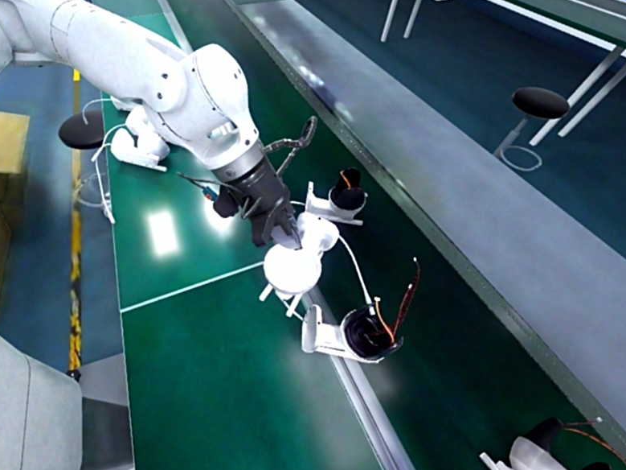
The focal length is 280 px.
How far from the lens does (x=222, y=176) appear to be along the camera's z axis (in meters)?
0.335

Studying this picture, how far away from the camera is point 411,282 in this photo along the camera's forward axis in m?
0.688

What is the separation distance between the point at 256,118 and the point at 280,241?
2.331 feet

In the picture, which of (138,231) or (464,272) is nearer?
(138,231)

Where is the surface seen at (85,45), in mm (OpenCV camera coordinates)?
(-247, -205, 265)

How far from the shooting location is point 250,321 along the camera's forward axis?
1.873ft

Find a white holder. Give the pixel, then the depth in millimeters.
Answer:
(286, 265), 458 millimeters

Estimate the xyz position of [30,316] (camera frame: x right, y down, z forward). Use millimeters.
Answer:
(-1410, 400, 1210)

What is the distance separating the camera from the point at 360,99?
1115mm

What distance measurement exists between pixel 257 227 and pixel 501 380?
0.555 meters

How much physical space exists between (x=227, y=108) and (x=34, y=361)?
36.2cm

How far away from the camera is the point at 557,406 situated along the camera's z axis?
23.06 inches

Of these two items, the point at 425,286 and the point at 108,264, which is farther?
the point at 108,264

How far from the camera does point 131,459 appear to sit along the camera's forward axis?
482 mm

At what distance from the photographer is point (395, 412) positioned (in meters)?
0.531

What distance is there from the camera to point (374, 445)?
49.4 centimetres

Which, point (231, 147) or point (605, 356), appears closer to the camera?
point (231, 147)

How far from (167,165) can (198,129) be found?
58.6 centimetres
